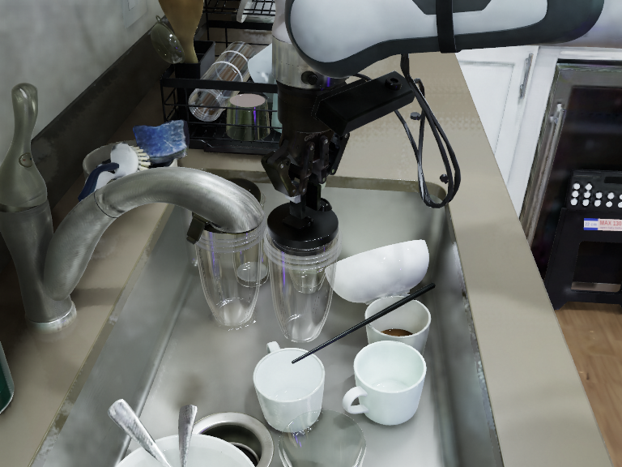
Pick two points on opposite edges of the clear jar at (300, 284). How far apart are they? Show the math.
True span ≈ 8.6 cm
Endpoints: (270, 284), (333, 285)
Apparent span = √((333 − 270)² + (285 − 284)²) = 63 px
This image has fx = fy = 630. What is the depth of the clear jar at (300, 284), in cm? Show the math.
Depth = focal length × true span / apparent span = 630 × 8.6 / 63 = 86.0 cm
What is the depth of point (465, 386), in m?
0.729
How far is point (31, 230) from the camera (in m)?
0.586
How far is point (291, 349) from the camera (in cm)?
81.2
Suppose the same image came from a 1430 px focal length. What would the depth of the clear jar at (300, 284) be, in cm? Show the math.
Depth = focal length × true span / apparent span = 1430 × 8.6 / 63 = 195.2 cm
